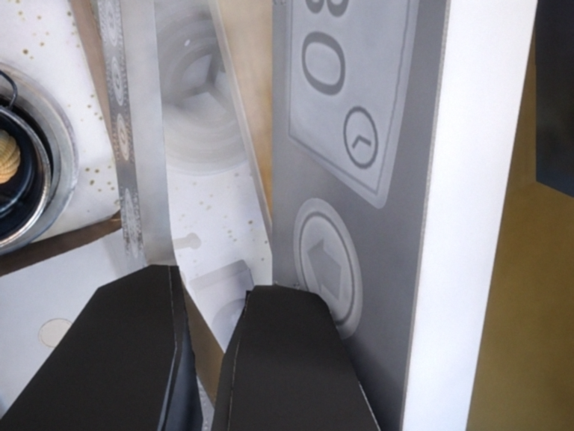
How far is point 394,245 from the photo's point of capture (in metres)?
0.060

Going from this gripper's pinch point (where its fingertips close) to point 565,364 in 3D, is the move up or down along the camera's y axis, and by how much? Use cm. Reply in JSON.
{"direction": "down", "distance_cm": 2.8}

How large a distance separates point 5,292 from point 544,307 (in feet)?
1.450

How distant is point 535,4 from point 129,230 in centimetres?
17.2

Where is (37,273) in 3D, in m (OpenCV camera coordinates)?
(-0.207, 0.048, 0.531)

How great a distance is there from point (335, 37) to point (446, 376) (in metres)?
0.036

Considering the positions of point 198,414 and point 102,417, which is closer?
point 102,417

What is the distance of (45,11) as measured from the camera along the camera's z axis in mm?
400

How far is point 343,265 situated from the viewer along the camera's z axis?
71 millimetres

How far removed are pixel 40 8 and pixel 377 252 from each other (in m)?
0.395

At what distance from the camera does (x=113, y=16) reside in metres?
0.169

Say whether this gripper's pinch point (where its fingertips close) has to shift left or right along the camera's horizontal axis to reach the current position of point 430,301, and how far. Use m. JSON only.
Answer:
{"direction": "right", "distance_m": 0.022}

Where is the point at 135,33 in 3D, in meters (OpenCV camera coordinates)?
(-0.039, -0.047, 0.164)

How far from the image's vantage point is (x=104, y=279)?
21.97 inches

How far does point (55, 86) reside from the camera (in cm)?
41.9

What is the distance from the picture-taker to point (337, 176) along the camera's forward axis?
2.69 inches

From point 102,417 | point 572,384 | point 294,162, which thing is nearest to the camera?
point 102,417

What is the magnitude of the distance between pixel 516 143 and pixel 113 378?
0.257 meters

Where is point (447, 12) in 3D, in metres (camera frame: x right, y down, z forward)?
(0.012, -0.015, 0.048)

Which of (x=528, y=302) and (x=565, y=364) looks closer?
(x=565, y=364)

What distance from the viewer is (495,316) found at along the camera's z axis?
8.85 inches

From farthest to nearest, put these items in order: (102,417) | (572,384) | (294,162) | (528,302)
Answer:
(528,302)
(572,384)
(294,162)
(102,417)

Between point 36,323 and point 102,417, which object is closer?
point 102,417

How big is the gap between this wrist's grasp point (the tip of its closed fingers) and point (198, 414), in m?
0.009

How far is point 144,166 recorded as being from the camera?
0.587 ft

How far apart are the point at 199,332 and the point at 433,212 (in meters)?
0.119

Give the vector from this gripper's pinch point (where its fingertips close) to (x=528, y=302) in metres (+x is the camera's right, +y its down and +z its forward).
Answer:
(0.094, 0.012, 0.142)
